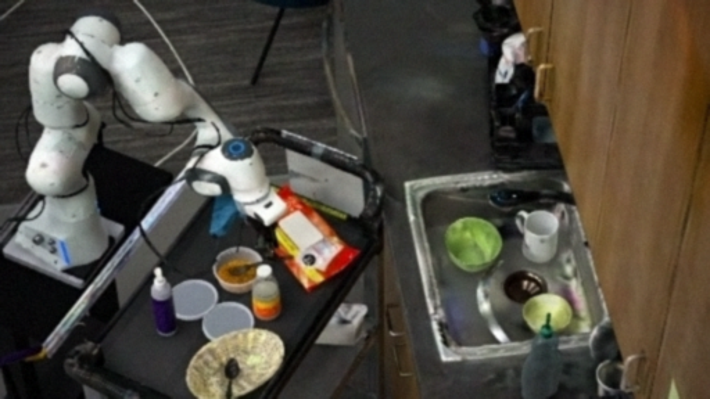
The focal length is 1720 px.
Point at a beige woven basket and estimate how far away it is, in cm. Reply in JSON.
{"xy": [248, 367], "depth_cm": 386.4}
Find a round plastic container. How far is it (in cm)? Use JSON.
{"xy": [225, 258], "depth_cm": 405.8}
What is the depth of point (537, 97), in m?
3.582
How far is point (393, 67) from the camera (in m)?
4.465
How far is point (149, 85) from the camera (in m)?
3.591
